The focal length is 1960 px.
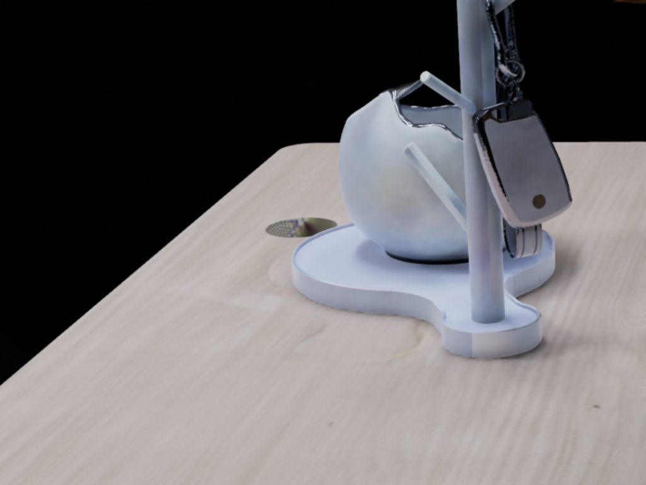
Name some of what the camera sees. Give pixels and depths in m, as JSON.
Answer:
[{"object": "white peg stand", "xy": [359, 265], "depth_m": 1.215}, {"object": "white car key fob", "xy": [512, 174], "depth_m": 1.049}]

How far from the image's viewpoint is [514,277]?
1.169m

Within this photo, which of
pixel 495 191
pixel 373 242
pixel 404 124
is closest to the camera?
pixel 495 191

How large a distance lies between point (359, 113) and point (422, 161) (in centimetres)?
11.8

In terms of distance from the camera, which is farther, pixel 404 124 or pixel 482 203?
pixel 404 124

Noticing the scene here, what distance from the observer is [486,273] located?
108.2cm

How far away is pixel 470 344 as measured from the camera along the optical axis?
3.531ft

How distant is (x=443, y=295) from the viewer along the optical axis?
3.756ft

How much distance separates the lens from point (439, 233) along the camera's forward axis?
1177 mm

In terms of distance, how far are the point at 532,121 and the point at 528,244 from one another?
2.66 inches

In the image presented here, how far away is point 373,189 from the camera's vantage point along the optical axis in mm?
1180

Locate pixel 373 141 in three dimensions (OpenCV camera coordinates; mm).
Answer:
(30, -61, 1180)

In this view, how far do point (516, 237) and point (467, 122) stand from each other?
7.1cm

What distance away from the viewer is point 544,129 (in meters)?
1.054

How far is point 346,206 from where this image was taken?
3.994ft

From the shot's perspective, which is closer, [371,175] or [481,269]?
[481,269]

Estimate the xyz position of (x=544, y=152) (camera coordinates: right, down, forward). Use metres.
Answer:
(0.119, -0.048, 1.055)

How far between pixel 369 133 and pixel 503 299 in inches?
5.98
